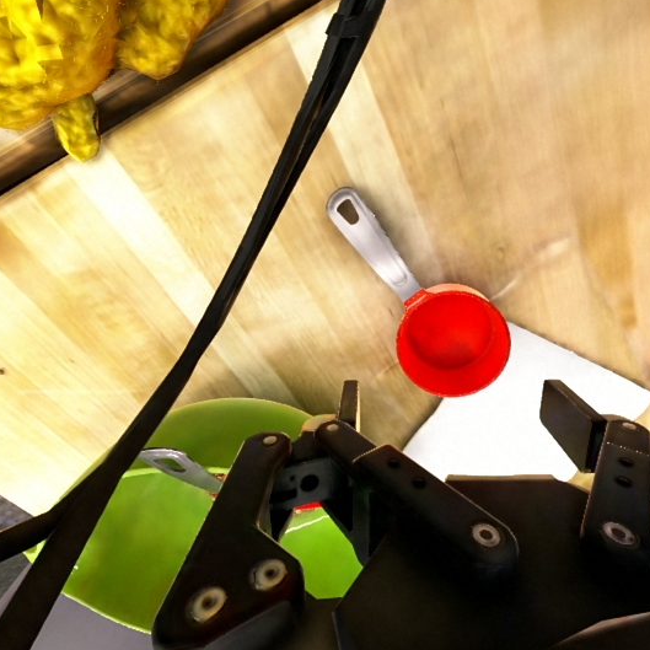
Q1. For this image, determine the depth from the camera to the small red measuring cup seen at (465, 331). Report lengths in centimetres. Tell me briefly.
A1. Maybe 20.3 cm.

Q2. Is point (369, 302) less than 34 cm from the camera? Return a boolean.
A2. True

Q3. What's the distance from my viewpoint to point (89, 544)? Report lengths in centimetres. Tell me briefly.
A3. Somewhere near 24.8 cm.

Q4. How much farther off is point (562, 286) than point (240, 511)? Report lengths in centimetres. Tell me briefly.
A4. Roughly 10.9 cm farther from the camera.

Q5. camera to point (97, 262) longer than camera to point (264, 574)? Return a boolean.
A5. True

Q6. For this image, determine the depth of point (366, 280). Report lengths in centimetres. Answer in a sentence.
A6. That's 20.8 cm.

